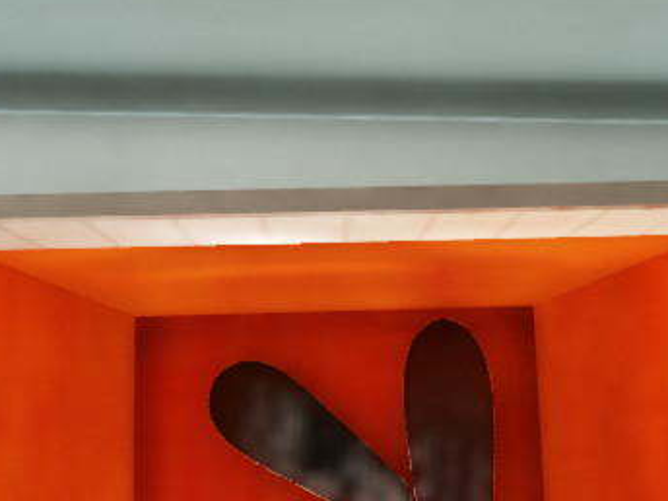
What's the camera depth reading for the spot at pixel (606, 16) (m)? Leave out the unit. 0.146
In this picture, how far from the camera is the dark elongated slab seen at (348, 476) (m)? Leave out the unit. 0.153
In this picture, how far from the camera is the spot at pixel (402, 367) (m)? Leave out the unit. 0.159
